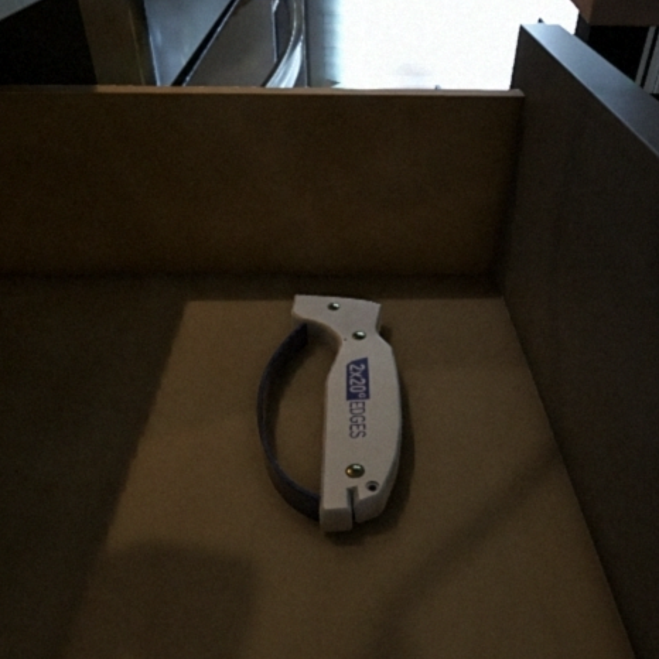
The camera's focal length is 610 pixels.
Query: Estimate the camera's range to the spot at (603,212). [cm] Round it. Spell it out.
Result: Twenty-two centimetres.
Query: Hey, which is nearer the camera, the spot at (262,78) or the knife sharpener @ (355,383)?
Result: The knife sharpener @ (355,383).
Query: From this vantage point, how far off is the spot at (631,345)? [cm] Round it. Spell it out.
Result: Twenty centimetres.
